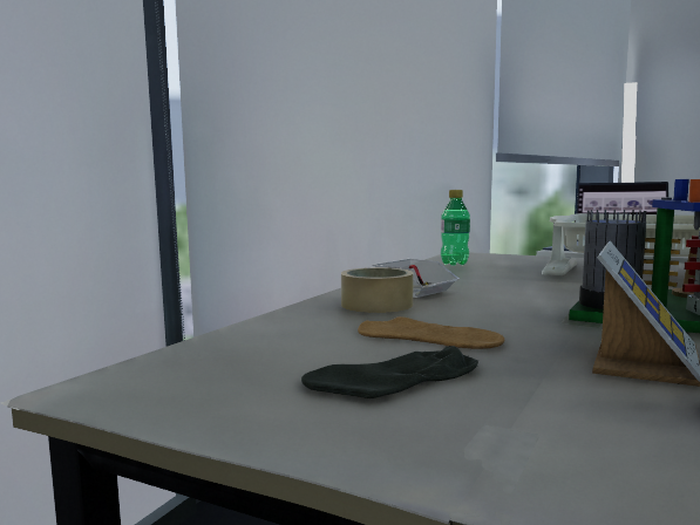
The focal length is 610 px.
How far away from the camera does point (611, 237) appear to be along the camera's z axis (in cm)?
78.5

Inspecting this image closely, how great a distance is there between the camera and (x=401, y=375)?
0.553 metres

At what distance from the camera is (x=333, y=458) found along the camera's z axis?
0.406 metres

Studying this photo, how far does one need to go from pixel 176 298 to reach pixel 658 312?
0.722 metres

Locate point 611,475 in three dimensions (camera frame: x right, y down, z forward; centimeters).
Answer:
(16.4, 13.4, 38.1)

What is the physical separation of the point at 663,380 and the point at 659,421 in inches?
3.97

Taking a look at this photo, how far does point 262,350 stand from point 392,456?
29.0 centimetres

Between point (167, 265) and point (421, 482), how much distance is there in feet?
2.357

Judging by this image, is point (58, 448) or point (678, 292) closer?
point (58, 448)

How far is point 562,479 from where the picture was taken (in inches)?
14.78

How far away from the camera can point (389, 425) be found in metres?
0.460

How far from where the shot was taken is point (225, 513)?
1.178 meters

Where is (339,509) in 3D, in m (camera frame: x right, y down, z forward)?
(-0.007, 0.152, 0.371)

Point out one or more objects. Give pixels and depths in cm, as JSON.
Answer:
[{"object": "chart", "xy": [630, 309], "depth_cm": 59.4}, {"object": "white basket", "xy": [562, 224], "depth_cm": 110.6}, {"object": "dark green sock", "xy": [382, 381], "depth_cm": 54.5}, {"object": "orange-tan sock", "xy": [468, 338], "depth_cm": 69.5}, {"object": "beige tape roll", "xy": [388, 294], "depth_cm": 85.2}]

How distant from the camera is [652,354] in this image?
58.9 centimetres

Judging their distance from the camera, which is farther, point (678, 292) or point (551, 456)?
point (678, 292)

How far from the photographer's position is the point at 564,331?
744 millimetres

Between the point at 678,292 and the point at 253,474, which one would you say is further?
the point at 678,292
